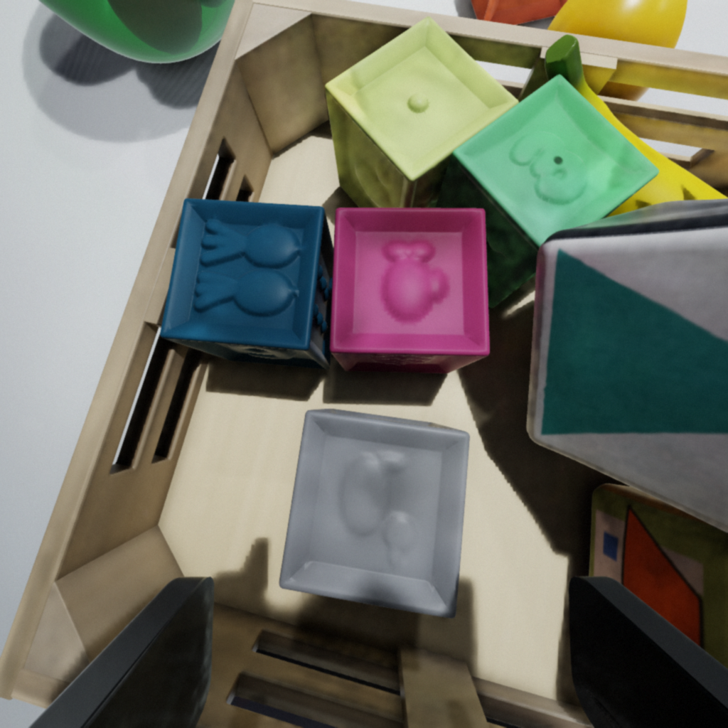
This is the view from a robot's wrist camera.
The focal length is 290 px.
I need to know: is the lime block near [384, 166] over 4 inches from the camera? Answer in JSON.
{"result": true}
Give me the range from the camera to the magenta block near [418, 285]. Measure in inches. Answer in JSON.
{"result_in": 4.0}
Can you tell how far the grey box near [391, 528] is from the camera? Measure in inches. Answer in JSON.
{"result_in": 3.6}
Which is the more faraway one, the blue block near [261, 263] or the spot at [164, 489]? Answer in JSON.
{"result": "spot at [164, 489]"}
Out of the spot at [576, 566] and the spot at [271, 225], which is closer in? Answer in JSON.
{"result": "spot at [271, 225]"}
